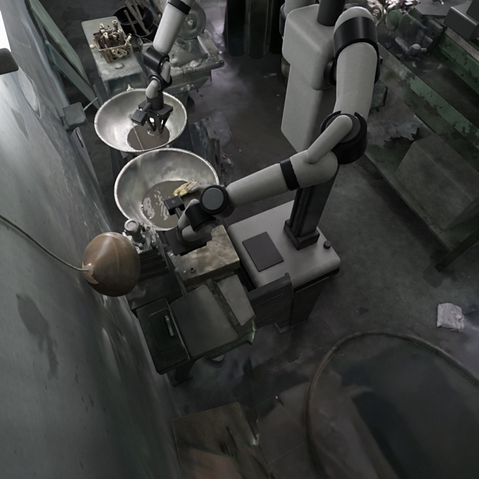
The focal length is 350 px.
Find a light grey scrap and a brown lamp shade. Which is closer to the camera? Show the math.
Light grey scrap: pixel (450, 320), depth ~ 183.4 cm
Brown lamp shade: pixel (115, 251), depth ~ 76.3 cm
Depths: 76.3 < 183.4
Closer to the camera: brown lamp shade
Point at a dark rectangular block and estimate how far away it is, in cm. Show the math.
Position in the image: (191, 318)
Opposite edges: (191, 291), (215, 349)
Size in the image = sqrt((215 - 191)**2 + (349 - 291)**2) = 63 px
True size ~ 17.5 cm
Distance from the camera = focal length * true size / size in the image = 350 * 17.5 / 63 = 97.2 cm
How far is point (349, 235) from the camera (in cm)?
213.0
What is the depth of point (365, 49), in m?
0.690
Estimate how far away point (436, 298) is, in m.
1.934
